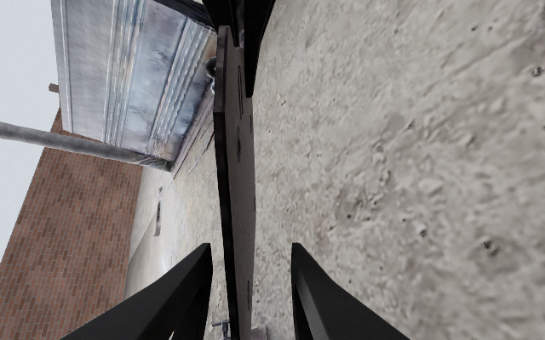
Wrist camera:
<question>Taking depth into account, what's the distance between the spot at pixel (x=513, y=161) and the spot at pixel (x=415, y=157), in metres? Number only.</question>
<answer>0.187</answer>
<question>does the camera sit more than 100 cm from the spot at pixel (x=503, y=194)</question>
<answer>No</answer>
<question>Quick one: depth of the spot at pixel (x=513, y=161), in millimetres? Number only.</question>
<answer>499</answer>
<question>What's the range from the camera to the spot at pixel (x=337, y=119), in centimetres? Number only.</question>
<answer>94.0</answer>
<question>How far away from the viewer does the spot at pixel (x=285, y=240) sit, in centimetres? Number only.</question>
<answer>108.2</answer>
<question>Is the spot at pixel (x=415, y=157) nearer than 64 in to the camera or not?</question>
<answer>Yes</answer>
